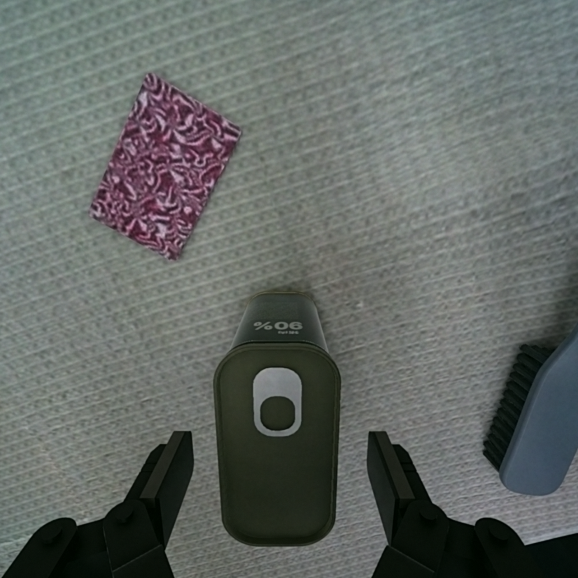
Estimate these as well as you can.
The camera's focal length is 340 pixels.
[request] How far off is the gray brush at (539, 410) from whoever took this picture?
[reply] 20.7 cm
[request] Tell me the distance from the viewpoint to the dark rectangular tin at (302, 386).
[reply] 13.9 cm
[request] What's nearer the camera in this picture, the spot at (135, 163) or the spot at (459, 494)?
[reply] The spot at (135, 163)
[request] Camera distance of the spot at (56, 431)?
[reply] 24.6 cm
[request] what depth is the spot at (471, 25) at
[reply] 18.4 cm
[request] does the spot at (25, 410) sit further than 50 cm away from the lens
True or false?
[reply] False
